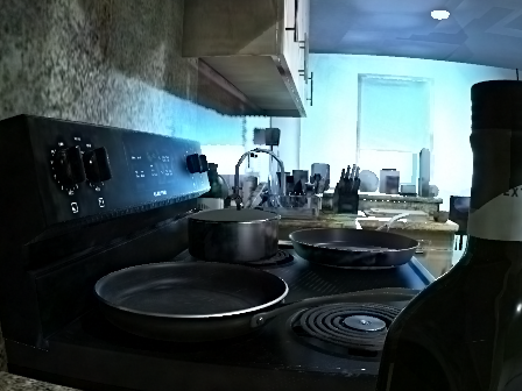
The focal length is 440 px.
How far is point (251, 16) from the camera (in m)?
1.14
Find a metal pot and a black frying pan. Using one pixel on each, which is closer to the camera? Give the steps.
Metal pot: at (221, 242), depth ≈ 93.2 cm
Black frying pan: at (217, 308), depth ≈ 63.5 cm
Comparison: 63.5 < 93.2
Closer: black frying pan
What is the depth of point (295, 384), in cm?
45.8
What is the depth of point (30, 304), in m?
0.49
